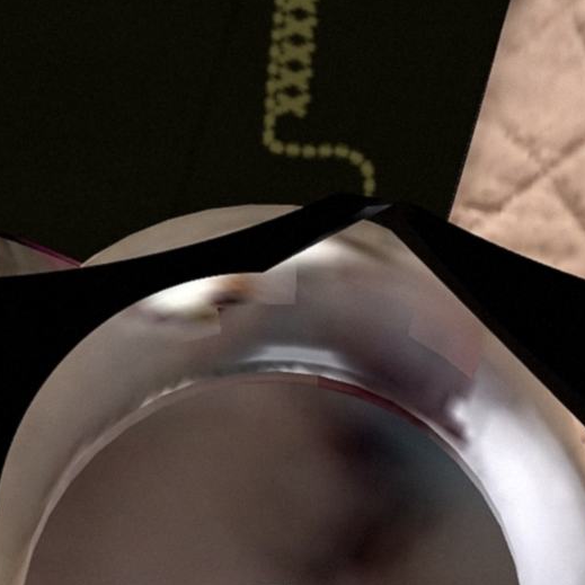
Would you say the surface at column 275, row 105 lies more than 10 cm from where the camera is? yep
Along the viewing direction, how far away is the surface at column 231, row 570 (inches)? It's about 2.6 in away.
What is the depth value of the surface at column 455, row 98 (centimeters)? It's roughly 20.1 cm from the lens.
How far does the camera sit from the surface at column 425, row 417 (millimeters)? Close to 73 mm.
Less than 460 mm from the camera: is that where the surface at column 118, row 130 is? yep
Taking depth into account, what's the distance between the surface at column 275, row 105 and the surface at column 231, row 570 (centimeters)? About 14.6 cm.
